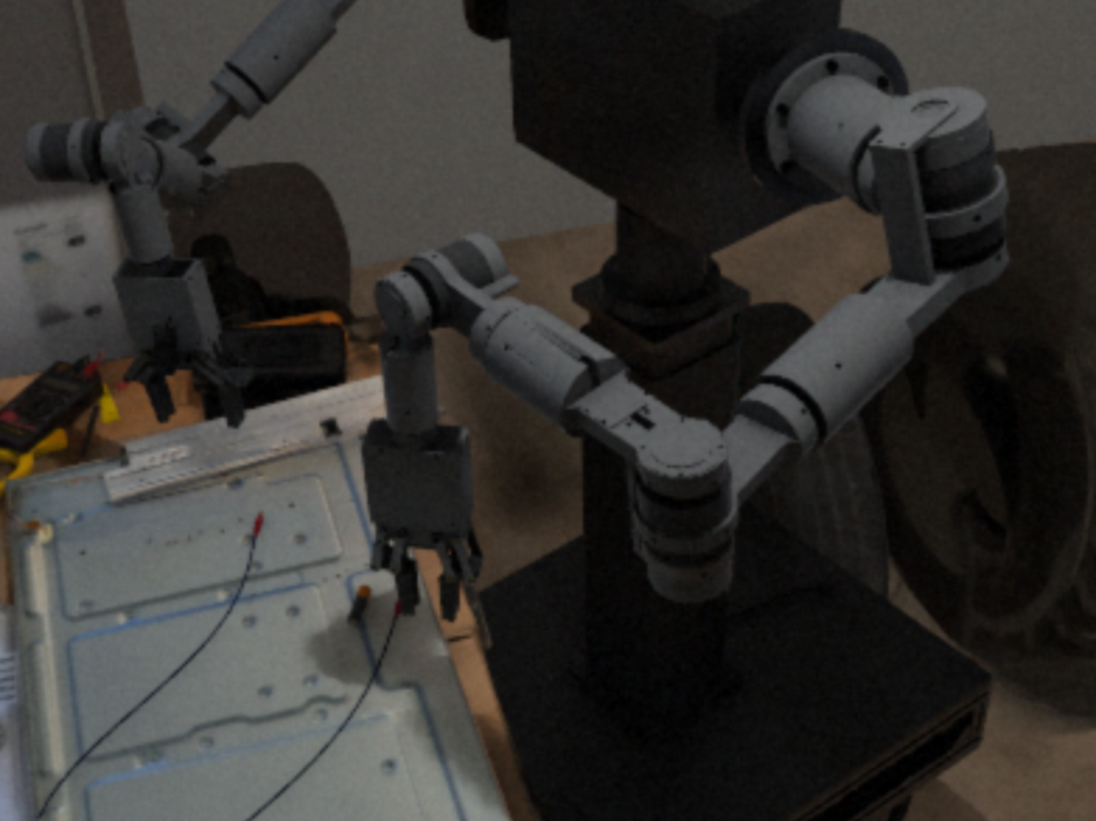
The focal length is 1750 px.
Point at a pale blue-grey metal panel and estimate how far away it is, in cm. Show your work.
Pixel: (374, 813)
Edge pixels: (28, 756), (448, 649)
Size in the image = √((448 - 28)² + (756 - 649)²) = 433 px
Physical size ≈ 42.9 cm
Depth = focal length · physical size / size in the image = 1750 · 42.9 / 433 = 173.4 cm
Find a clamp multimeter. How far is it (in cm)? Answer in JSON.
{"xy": [60, 385], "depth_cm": 219.2}
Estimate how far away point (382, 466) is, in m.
1.57
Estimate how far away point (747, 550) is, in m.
2.57
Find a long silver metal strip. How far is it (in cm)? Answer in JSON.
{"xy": [161, 458], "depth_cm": 203.8}
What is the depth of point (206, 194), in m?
2.04
